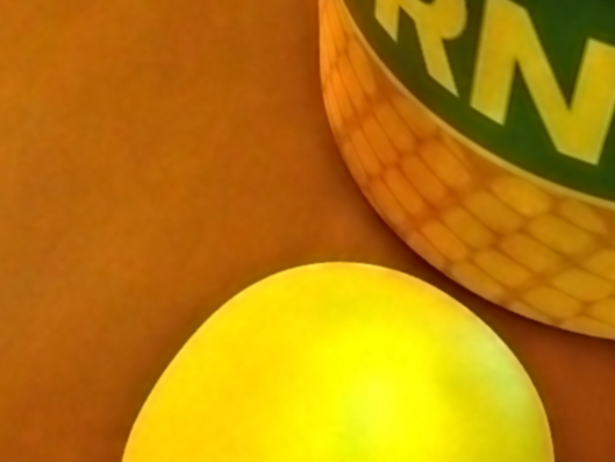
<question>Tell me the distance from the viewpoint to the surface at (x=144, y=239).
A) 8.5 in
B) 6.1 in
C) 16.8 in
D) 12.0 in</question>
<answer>B</answer>
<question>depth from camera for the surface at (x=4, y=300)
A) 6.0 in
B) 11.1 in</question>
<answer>A</answer>
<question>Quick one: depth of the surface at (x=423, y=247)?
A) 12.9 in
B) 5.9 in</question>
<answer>B</answer>
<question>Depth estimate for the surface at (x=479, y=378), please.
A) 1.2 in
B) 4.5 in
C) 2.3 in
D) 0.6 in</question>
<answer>B</answer>
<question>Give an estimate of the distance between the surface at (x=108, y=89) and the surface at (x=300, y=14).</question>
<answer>0.9 in</answer>
